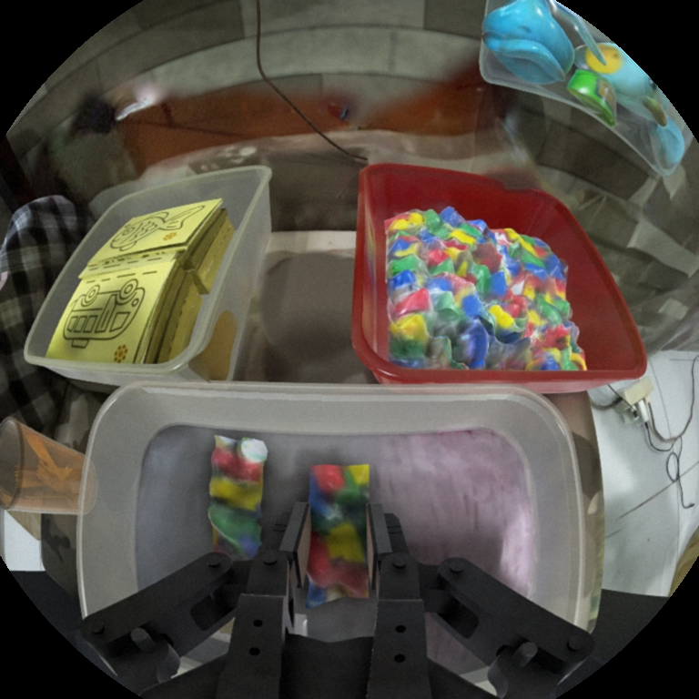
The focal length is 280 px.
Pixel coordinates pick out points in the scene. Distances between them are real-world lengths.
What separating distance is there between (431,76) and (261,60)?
0.510ft

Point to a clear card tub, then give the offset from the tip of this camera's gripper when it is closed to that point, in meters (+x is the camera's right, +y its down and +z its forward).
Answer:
(229,315), offset (-0.065, -0.100, 0.044)

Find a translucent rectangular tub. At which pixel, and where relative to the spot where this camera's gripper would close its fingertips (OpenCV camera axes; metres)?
[117,499], offset (-0.136, 0.010, 0.002)

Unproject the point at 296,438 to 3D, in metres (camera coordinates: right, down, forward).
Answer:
(-0.030, 0.050, 0.149)

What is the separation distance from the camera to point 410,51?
128 mm

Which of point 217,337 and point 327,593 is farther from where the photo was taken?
point 217,337

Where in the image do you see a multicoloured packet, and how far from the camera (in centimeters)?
(335, 565), 9.9 centimeters

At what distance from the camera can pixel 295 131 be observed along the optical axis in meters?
0.191

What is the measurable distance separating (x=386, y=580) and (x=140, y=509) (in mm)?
156

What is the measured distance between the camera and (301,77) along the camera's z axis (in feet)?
0.551

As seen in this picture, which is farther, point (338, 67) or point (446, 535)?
point (338, 67)

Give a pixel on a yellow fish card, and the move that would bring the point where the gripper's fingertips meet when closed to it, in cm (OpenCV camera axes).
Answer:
(182, 217), offset (-14.4, -19.9, 9.0)

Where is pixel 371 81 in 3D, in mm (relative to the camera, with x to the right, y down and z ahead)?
(19, -230, 161)

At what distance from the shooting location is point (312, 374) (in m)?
0.179

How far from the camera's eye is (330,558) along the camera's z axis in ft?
0.330

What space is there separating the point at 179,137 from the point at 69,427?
0.926 feet

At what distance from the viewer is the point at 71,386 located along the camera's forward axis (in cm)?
16.9

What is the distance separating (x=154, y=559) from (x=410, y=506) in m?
0.157

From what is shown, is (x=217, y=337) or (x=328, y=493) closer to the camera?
(x=328, y=493)

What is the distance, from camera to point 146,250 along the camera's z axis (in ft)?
0.569

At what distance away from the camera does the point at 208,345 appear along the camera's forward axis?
0.125 meters
